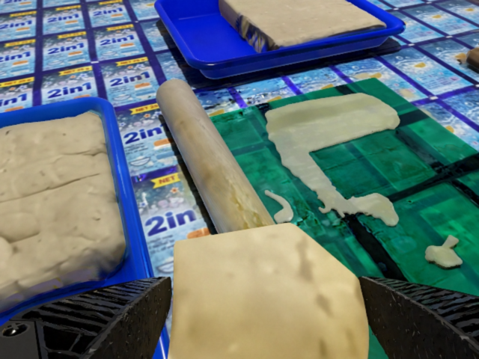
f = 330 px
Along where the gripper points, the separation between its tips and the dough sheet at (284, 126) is 25.0 cm.
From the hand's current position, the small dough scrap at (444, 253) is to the right.
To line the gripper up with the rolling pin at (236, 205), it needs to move 1.1 cm to the left.
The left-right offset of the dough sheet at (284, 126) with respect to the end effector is 4.2 cm to the right.
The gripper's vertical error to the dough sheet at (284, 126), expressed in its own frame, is 7.8 cm up.
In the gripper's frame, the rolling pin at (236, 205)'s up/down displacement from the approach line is 1.1 cm up.
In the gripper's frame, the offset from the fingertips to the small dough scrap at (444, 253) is 15.3 cm to the right, 3.0 cm down and 12.7 cm forward.
